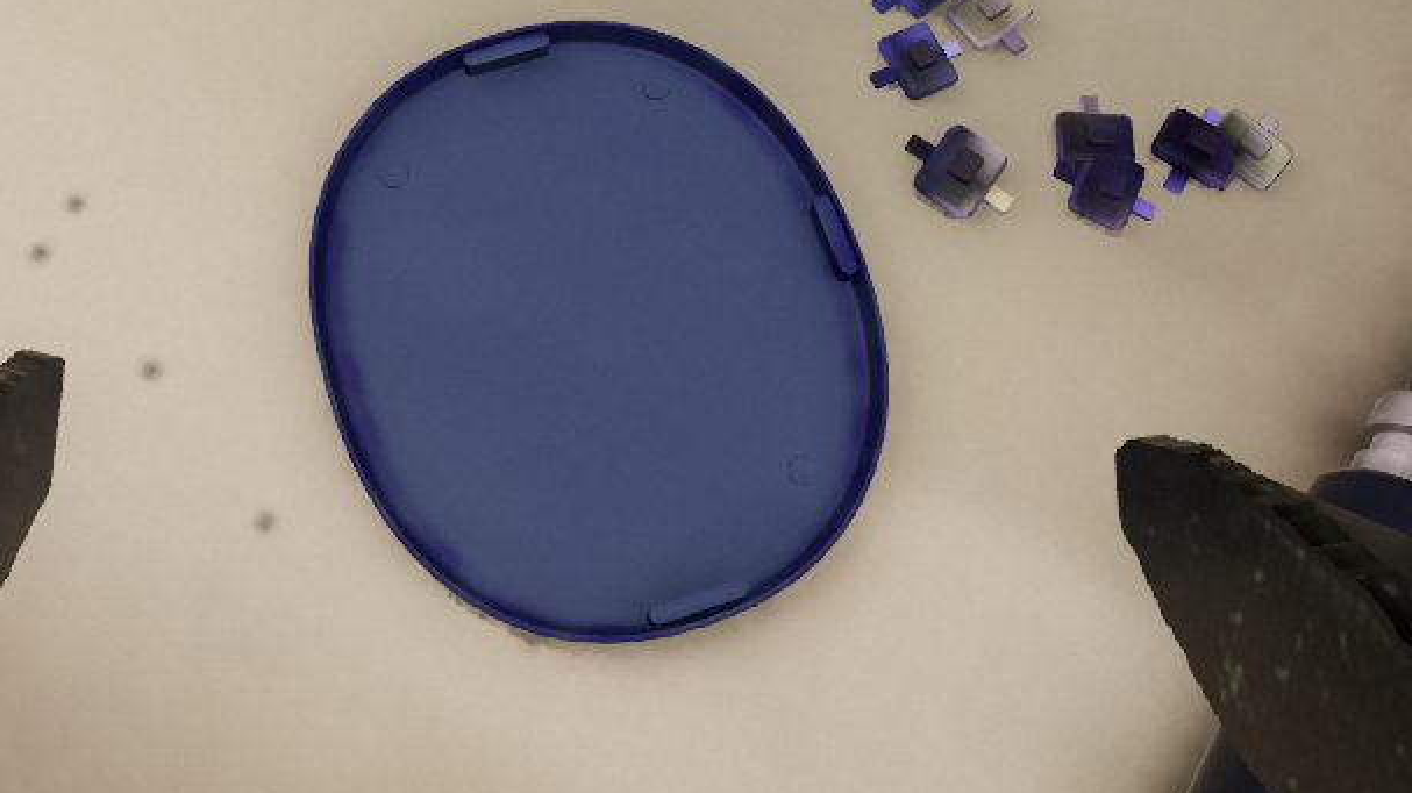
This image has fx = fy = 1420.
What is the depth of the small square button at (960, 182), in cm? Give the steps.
True size ≈ 1.3 cm
Opposite edges: (951, 125), (966, 218)
Size in the image = √((966 − 951)² + (218 − 125)²) = 94 px
Depth = focal length × true size / size in the image = 1420 × 1.3 / 94 = 19.6 cm
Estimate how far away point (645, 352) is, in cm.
18.2
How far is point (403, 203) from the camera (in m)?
0.188
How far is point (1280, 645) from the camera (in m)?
0.095
